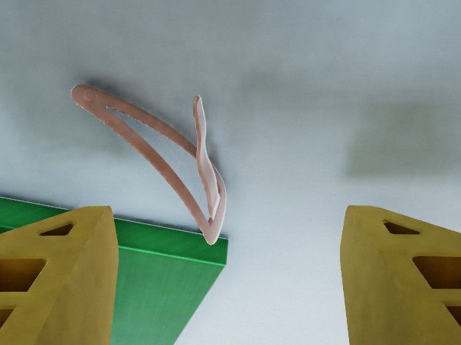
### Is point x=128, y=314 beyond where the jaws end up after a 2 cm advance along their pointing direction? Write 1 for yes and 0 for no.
1

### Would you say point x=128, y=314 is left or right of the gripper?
My answer: left.

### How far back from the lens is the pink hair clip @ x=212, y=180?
About 10.1 cm.

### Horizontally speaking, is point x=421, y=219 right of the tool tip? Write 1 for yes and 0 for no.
1

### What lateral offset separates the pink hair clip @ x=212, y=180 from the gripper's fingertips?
Around 0.3 cm left.

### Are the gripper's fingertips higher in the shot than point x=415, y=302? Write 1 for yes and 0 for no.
1.

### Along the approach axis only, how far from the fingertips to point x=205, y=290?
Approx. 2.2 cm.

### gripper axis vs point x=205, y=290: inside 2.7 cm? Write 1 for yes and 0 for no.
0

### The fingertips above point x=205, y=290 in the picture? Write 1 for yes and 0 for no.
1.

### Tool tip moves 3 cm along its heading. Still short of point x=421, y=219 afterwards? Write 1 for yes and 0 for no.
0

